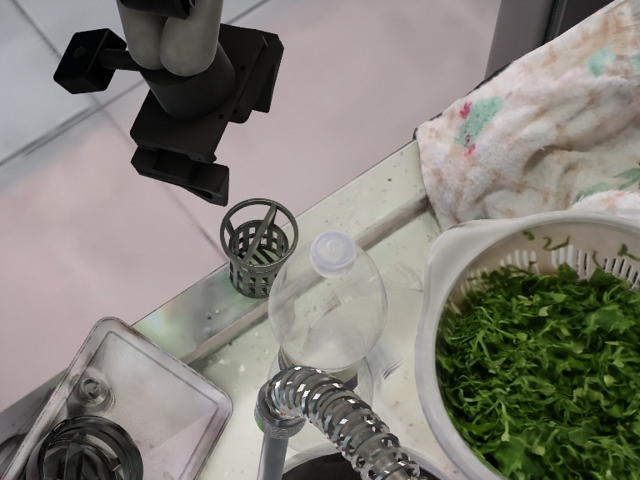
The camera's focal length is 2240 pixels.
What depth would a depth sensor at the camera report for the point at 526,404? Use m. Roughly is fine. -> Approx. 1.6m.
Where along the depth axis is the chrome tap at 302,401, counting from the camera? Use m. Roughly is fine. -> Approx. 1.1m.
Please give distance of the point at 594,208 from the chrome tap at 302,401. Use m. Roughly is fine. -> Approx. 0.7m.
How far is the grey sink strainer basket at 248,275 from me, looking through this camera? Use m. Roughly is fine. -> Approx. 1.7m.
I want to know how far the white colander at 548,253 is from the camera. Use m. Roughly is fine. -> Approx. 1.7m.
